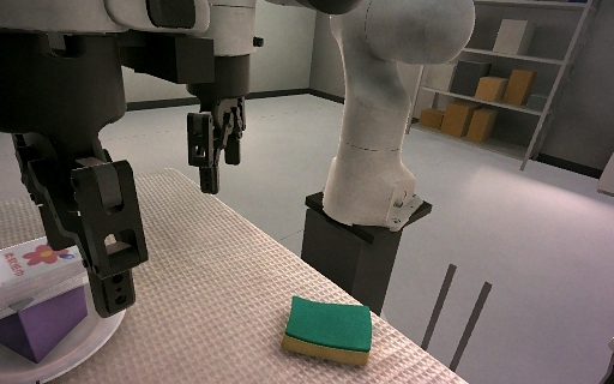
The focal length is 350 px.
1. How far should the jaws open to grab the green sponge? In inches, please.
Somewhere near 2.5 in.
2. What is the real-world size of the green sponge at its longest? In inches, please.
It measures roughly 3.7 in.
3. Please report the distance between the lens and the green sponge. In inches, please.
15.3 in or so.
